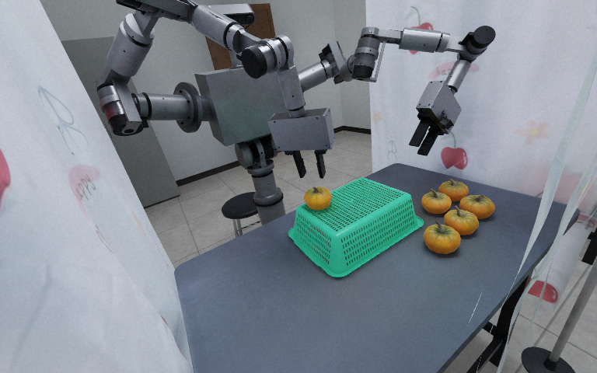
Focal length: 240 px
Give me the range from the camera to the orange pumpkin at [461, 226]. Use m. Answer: I'd estimate 0.624 meters.
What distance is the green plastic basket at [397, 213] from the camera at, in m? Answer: The green plastic basket at [397, 213] sits about 0.660 meters away.
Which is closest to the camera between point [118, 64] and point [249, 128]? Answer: Point [118, 64], I think.
